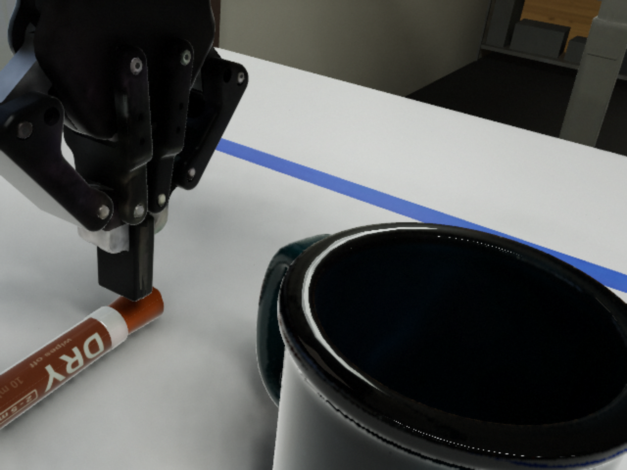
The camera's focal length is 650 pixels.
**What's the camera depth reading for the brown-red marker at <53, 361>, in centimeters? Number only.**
25.2

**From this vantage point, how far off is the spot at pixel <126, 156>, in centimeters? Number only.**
22.9

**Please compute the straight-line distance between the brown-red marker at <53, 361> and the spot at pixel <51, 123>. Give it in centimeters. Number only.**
10.0

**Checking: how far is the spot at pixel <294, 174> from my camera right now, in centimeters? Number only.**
47.7

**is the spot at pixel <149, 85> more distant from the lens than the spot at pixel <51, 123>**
Yes.

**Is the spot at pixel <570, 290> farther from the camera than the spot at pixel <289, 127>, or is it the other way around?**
spot at pixel <289, 127>

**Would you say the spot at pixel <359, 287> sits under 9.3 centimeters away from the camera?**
No.

